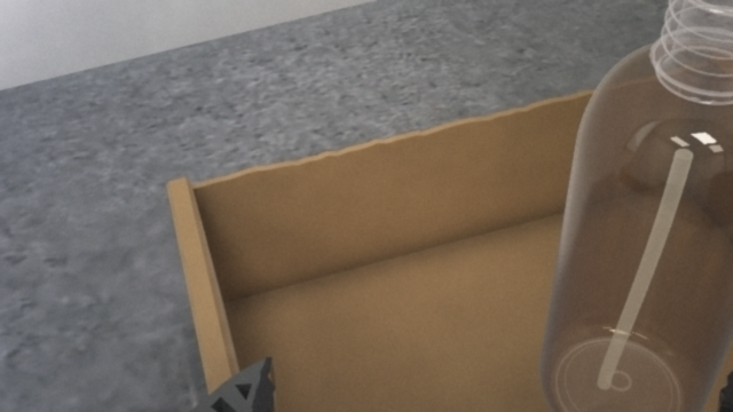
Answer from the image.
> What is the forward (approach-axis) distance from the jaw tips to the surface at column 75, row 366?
8.5 cm
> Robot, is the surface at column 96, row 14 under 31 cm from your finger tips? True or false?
true
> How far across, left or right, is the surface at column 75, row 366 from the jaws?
7.5 cm to the left
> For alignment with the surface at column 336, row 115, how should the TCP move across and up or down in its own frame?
0.5 cm to the left / 2.5 cm down
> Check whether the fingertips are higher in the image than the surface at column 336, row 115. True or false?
false
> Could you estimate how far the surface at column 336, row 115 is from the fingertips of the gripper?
18.1 cm
